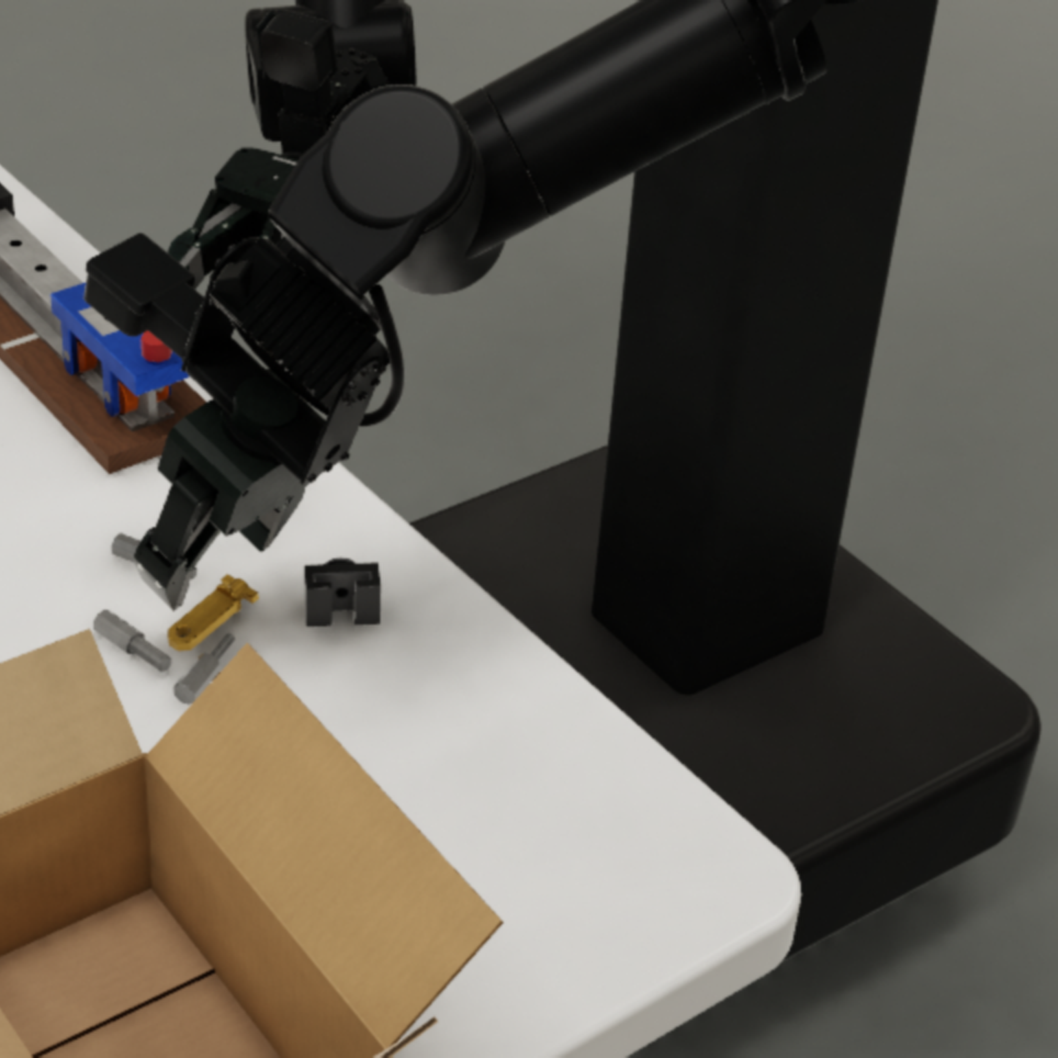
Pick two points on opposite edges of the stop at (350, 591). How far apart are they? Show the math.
True span ≈ 4.4 cm
Endpoints: (305, 591), (379, 591)
Span in pixels = 379 − 305 = 74 px
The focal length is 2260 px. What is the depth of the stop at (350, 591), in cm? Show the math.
Distance = focal length × true span / span in pixels = 2260 × 4.4 / 74 = 134.4 cm
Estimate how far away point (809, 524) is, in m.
2.06
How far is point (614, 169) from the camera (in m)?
1.13
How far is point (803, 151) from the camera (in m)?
1.77
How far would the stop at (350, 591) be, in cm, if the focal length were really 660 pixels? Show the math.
Distance = focal length × true span / span in pixels = 660 × 4.4 / 74 = 39.2 cm
